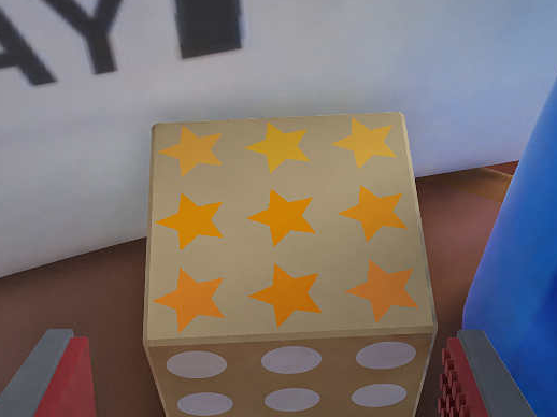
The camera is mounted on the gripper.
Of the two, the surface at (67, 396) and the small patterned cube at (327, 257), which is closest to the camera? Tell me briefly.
Should be the surface at (67, 396).
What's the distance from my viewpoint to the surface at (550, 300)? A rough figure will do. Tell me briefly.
Roughly 7 inches from the viewpoint.
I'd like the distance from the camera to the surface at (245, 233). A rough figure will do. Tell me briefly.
7 inches, roughly.
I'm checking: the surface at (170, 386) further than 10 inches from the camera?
nope
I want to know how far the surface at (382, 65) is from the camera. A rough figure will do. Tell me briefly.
Roughly 8 inches from the viewpoint.
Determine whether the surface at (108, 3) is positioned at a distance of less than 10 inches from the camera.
yep
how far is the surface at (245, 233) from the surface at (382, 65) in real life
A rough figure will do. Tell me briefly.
About 2 inches, straight-line.
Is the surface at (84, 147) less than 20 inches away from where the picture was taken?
yep
